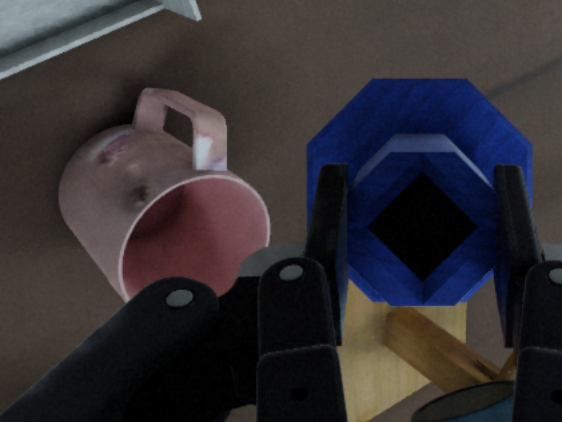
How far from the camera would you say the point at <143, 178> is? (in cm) 37.2
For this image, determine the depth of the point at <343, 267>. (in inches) 6.1
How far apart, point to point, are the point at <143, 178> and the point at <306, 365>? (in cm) 27.6
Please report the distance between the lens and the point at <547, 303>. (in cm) 11.7
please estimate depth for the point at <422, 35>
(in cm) 53.3
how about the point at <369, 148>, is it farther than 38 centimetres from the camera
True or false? False
